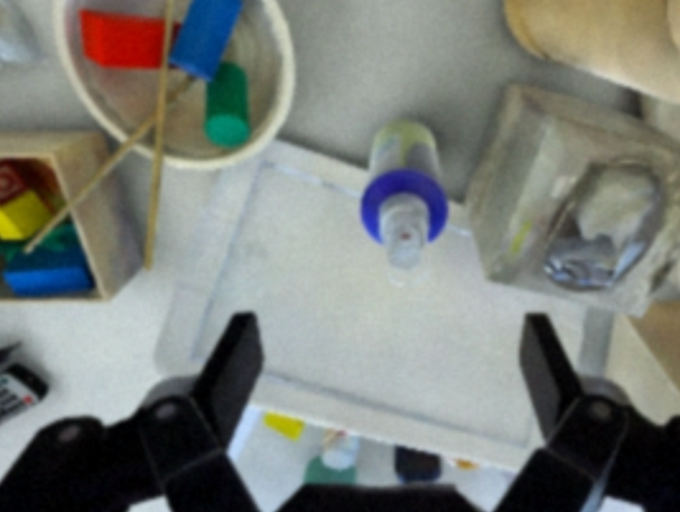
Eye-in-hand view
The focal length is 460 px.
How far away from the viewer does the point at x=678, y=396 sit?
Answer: 32.2 cm or so.
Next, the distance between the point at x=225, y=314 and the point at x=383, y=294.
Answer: 12.4 cm or so.
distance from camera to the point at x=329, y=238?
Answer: 38.0 cm or so.
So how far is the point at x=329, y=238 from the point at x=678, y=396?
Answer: Approximately 30.1 cm.
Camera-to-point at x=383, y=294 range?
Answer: Its depth is about 37.9 cm.
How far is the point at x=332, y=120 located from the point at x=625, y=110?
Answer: Roughly 23.8 cm.
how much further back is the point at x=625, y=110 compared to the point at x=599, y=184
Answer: Looks like 9.9 cm.
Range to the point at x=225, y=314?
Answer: Approximately 36.9 cm.
